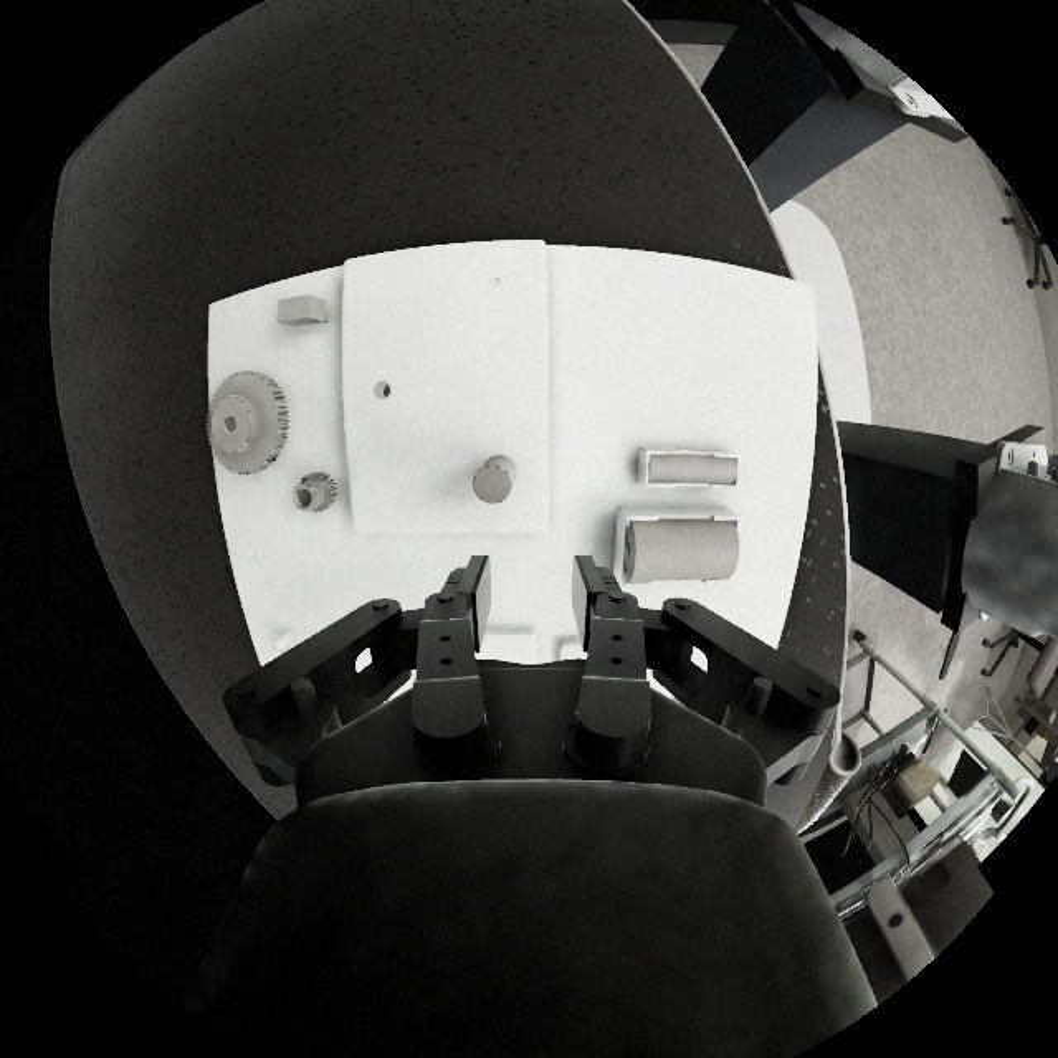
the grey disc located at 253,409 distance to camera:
187mm
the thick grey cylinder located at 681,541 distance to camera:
191mm
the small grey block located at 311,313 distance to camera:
165mm
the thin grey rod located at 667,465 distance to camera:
196mm
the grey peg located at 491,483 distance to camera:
164mm
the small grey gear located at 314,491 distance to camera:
195mm
